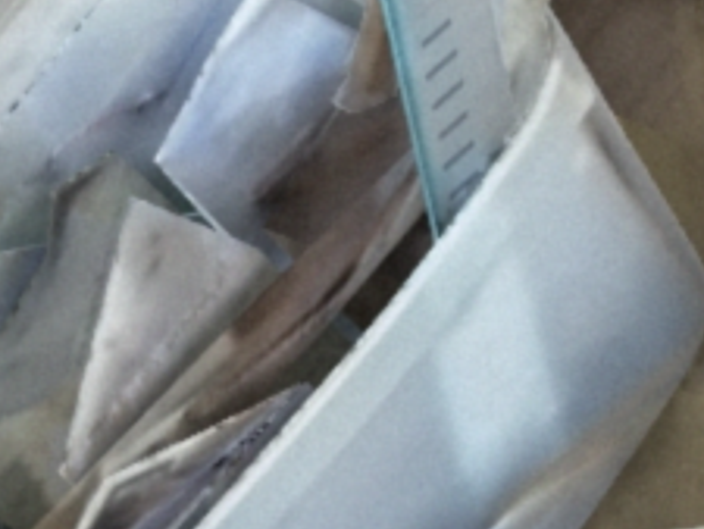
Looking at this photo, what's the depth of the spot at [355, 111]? 1.183 m
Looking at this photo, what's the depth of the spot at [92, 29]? 1.173 m
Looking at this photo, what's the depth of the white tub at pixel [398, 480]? 1.112 m
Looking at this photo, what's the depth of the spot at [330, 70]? 1.189 m
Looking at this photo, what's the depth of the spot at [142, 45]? 1.185 m
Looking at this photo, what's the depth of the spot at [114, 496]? 1.087 m
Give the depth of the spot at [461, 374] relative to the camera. 1.110 m
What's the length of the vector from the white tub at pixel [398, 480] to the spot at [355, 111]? 0.109 m
